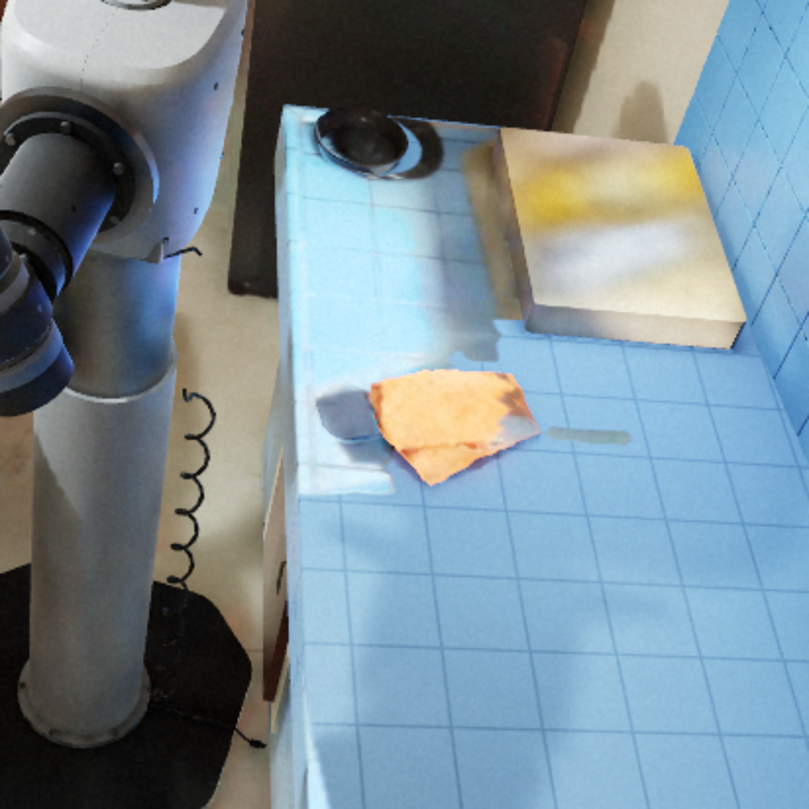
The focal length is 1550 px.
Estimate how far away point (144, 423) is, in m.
1.96
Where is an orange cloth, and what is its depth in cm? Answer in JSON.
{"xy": [484, 423], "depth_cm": 205.3}
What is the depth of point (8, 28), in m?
1.50
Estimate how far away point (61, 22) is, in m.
1.51
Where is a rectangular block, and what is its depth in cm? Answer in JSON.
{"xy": [568, 222], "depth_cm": 230.7}
